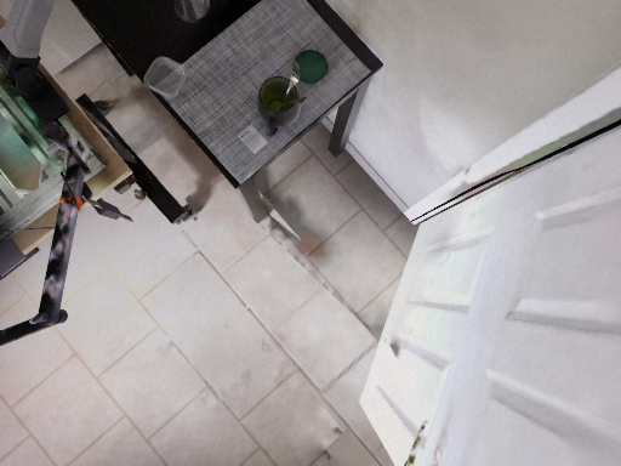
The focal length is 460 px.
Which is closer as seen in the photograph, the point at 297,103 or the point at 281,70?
the point at 297,103

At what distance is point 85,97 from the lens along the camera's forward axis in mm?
1770

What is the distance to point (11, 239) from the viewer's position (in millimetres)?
1091

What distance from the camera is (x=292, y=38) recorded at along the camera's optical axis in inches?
46.11

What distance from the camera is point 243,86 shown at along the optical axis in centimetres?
115.0

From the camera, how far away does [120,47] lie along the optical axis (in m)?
1.151

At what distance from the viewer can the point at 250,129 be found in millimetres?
1136

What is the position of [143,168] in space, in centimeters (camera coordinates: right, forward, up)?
(-63.6, 173.7, 24.8)

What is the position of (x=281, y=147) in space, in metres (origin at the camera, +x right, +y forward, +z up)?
(-0.071, 1.134, 0.213)

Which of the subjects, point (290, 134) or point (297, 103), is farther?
point (290, 134)

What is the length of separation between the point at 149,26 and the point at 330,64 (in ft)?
1.545

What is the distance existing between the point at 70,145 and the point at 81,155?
0.050 meters

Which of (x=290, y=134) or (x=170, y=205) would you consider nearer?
(x=290, y=134)

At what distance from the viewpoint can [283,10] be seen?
3.859ft

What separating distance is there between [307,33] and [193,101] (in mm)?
342

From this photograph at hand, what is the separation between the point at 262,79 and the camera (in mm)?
1154

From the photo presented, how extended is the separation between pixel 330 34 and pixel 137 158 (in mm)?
938
